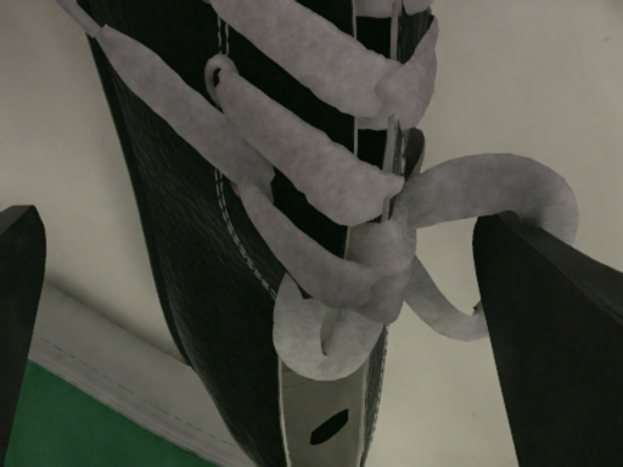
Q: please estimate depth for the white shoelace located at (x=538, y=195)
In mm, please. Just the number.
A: 119
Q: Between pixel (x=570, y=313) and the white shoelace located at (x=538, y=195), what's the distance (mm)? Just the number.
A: 21
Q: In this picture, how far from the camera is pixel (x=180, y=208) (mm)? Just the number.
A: 161
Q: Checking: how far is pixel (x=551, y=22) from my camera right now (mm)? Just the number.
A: 194
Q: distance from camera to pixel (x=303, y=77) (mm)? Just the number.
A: 108
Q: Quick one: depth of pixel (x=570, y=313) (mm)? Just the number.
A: 107
